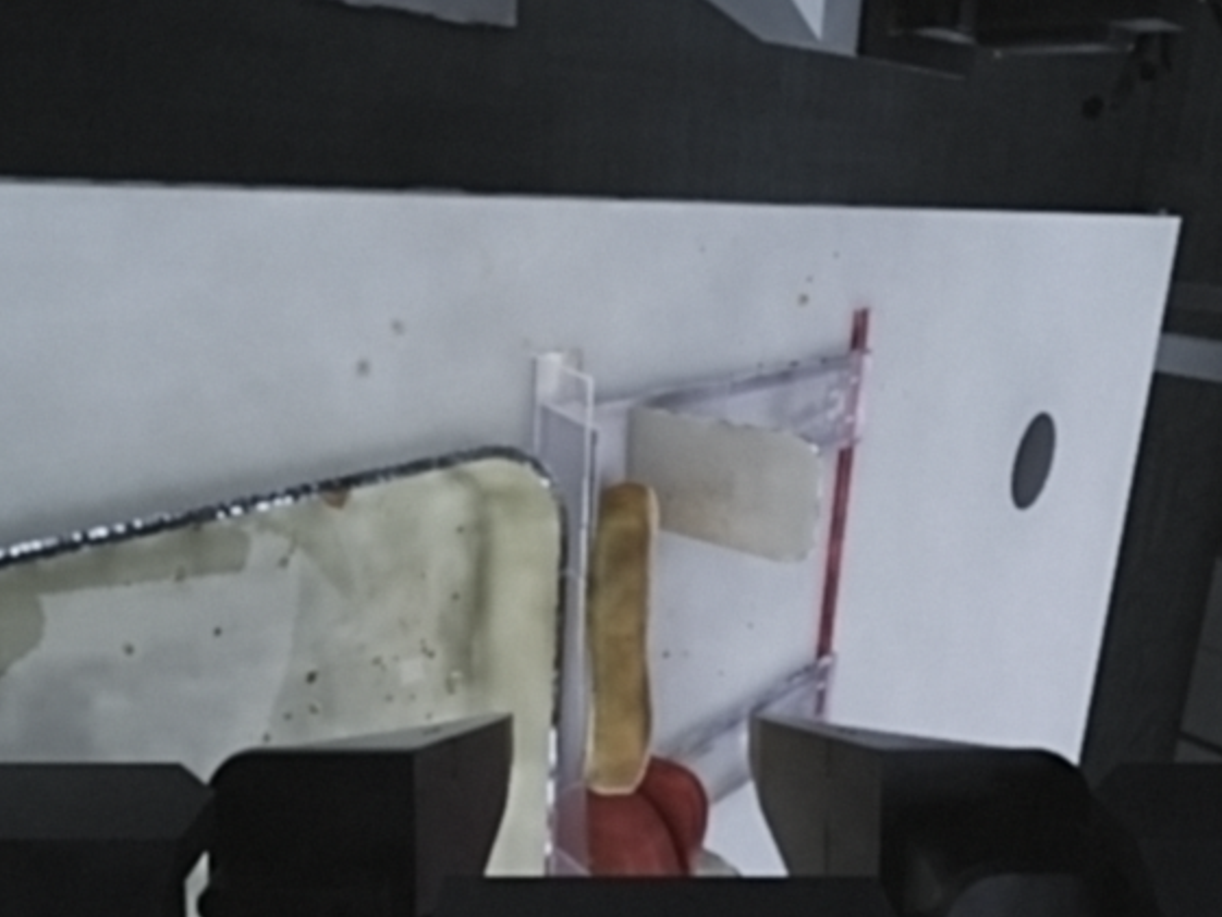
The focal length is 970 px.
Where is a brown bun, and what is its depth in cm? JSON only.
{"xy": [608, 765], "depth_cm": 24.4}
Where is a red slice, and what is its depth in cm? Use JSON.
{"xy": [689, 811], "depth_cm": 28.4}
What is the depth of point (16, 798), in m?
0.119
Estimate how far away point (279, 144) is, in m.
0.988
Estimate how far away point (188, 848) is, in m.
0.113
